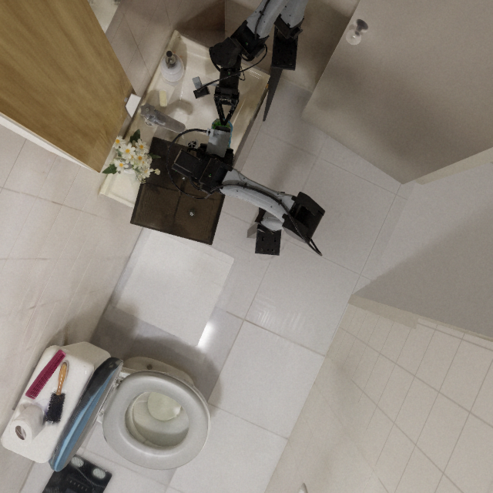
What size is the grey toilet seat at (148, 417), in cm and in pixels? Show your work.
True size ≈ 44.2 cm
Endpoints: (110, 398), (204, 445)
Size in the image = √((204 − 110)² + (445 − 398)²) = 105 px
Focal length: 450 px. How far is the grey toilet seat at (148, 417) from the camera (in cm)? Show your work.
Depth = focal length × true size / size in the image = 450 × 44.2 / 105 = 189.4 cm
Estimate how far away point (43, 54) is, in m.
0.582
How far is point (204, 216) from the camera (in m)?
1.474
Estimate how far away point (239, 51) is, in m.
1.223
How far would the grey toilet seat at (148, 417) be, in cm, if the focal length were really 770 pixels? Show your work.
Depth = focal length × true size / size in the image = 770 × 44.2 / 105 = 324.1 cm
